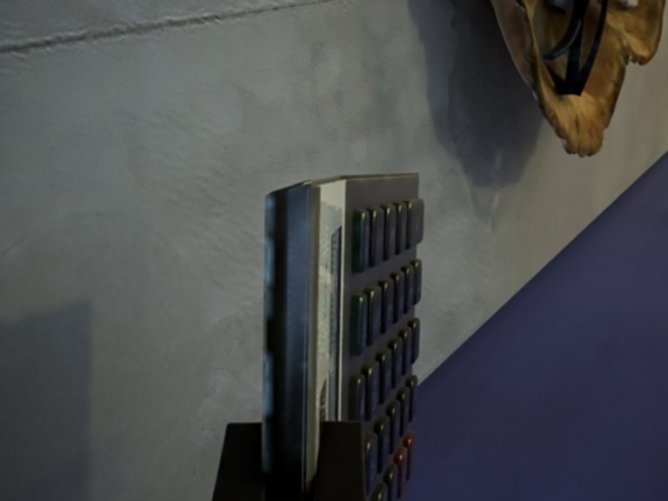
<question>Camera-to-silver calculator at (x=311, y=248) range, in m?</question>
<answer>0.110</answer>
<question>Camera-to-point (x=644, y=496) range, in m?</question>
<answer>0.393</answer>
<question>Camera-to-point (x=362, y=298) range, in m?</question>
<answer>0.168</answer>
